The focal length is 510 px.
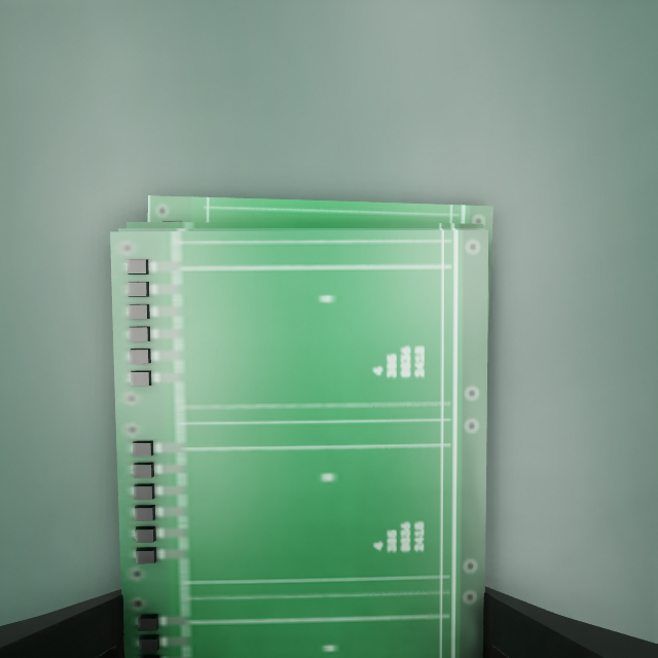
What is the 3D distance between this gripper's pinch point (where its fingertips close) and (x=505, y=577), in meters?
0.05

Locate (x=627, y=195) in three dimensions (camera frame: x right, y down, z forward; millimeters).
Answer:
(72, -32, 124)

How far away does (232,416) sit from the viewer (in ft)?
0.36

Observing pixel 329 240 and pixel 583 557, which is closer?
pixel 329 240

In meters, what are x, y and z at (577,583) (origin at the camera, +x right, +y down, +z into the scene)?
(0.063, 0.065, 0.130)

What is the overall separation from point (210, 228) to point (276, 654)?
0.10m

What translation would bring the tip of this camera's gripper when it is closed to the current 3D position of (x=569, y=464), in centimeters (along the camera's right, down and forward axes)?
(6.5, -3.5, 0.3)

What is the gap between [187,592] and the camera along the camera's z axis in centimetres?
11.2

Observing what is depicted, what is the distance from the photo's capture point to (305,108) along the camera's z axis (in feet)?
0.40

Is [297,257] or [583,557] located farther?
[583,557]

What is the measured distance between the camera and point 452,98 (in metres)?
0.12

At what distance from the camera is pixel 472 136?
0.12 m

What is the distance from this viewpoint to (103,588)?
0.13 m

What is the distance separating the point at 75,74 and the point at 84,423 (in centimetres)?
8.2

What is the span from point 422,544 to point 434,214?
7.5 centimetres

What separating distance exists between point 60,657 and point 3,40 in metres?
0.13

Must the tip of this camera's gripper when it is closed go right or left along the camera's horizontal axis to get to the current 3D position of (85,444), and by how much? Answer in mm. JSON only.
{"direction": "left", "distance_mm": 54}

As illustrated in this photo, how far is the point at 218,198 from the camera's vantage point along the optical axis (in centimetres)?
11.8

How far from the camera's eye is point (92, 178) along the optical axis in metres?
0.12

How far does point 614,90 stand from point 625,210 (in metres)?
0.03

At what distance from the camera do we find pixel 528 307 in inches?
4.93

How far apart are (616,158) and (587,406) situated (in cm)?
6.1

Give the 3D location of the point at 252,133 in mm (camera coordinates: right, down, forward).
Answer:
(-18, -46, 121)
